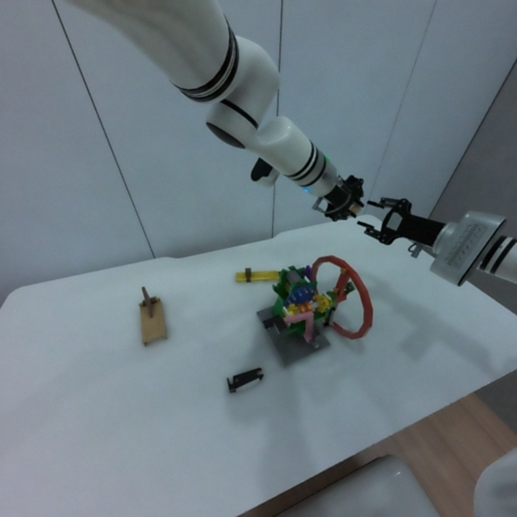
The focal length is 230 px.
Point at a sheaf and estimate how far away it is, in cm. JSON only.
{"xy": [274, 274], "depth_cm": 64.8}
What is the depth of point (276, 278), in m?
0.640
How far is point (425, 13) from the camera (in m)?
0.555
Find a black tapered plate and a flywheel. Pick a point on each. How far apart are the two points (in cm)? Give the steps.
Black tapered plate: pixel (247, 381), depth: about 43.9 cm
Flywheel: pixel (357, 283), depth: about 39.7 cm
Offset in the image plane: about 27.4 cm
Depth offset = 43.9 - 39.7 = 4.2 cm
Distance = sqrt(offset in the image plane^2 + depth offset^2) = sqrt(27.4^2 + 4.2^2) = 27.7 cm
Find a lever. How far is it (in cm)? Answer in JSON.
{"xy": [283, 327], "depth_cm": 38.1}
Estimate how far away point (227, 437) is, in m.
0.377
